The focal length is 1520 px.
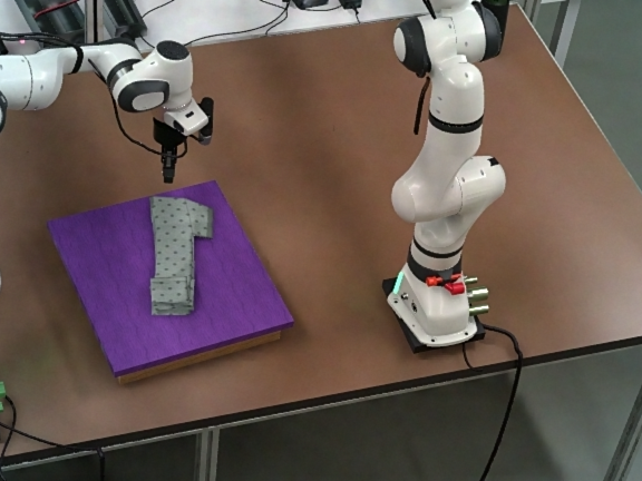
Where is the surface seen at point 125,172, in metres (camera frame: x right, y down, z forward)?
(-0.474, -0.166, 3.695)

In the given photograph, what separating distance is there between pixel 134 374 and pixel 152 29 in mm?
1193

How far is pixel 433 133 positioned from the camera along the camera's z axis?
309.6 cm

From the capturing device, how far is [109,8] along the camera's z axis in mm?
4051

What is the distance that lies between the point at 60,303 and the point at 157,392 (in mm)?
329

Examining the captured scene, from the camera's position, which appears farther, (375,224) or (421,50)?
(375,224)

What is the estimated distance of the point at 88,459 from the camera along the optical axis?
3976mm

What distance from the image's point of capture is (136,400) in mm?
3229

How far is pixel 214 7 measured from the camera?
417.1 centimetres

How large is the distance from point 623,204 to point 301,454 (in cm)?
107.3

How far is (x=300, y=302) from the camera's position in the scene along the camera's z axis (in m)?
3.461

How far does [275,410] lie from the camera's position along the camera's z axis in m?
3.270

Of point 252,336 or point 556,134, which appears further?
point 556,134

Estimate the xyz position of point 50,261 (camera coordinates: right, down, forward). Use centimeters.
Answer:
(-61.6, 4.7, 347.5)

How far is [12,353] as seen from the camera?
3.283 m

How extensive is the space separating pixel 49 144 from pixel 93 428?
2.844 feet

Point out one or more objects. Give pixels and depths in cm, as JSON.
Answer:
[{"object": "board", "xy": [242, 312], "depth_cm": 332.4}]
